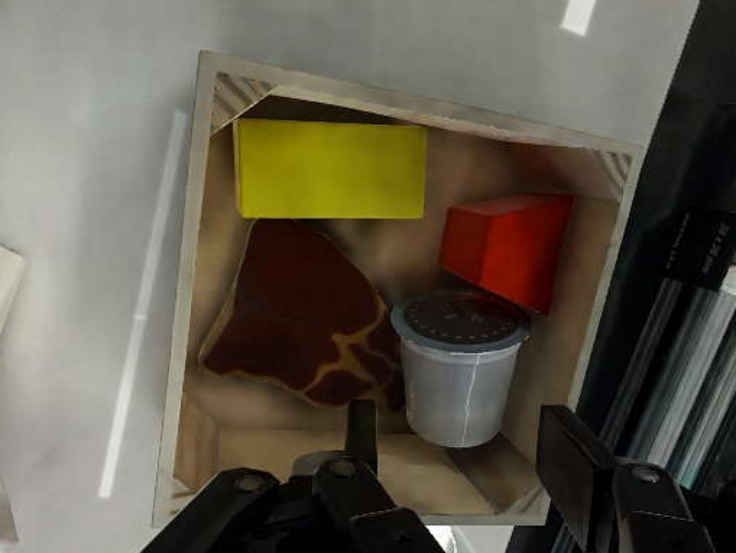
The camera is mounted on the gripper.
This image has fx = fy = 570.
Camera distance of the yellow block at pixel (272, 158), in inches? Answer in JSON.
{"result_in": 7}

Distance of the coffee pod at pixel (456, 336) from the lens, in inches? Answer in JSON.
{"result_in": 8}

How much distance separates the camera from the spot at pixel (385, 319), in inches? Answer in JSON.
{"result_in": 9}

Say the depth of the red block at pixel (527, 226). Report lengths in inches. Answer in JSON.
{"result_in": 8}

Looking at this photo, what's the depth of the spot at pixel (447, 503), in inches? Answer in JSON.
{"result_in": 8}

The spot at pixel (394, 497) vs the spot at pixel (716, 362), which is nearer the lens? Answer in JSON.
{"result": "spot at pixel (394, 497)"}

